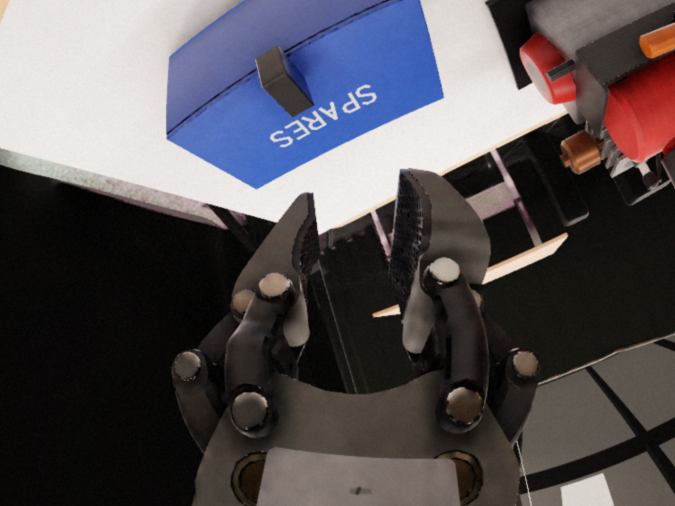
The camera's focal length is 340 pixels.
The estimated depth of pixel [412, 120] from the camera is 32.8 cm.
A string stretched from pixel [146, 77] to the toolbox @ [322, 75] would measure 13.5 cm.
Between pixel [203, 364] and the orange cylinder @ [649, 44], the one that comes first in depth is pixel [203, 364].
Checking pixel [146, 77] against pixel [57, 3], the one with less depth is pixel [57, 3].
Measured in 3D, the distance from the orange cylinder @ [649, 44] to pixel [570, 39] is 6.8 cm.
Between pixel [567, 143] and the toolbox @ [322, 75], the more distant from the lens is pixel [567, 143].
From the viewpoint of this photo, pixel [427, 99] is 18.3 cm away.
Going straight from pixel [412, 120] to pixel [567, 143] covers 15.9 cm.
